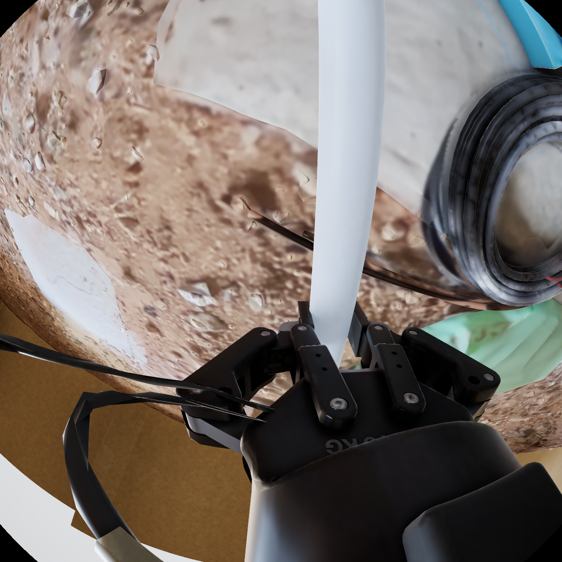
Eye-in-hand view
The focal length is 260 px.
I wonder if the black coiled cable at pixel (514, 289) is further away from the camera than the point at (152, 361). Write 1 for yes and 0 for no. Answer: 0
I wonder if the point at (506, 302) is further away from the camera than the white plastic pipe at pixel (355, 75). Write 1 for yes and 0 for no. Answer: 1
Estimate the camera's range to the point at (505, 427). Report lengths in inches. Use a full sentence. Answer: From where the picture was taken, the point at (505, 427) is about 24.9 inches away.
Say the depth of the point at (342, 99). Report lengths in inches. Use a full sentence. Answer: The point at (342, 99) appears at a camera distance of 3.0 inches.
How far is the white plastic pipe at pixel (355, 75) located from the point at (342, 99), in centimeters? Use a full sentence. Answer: The estimated distance from the point at (342, 99) to the white plastic pipe at pixel (355, 75) is 1.1 centimeters.
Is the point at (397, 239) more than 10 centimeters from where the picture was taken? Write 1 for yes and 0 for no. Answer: 1
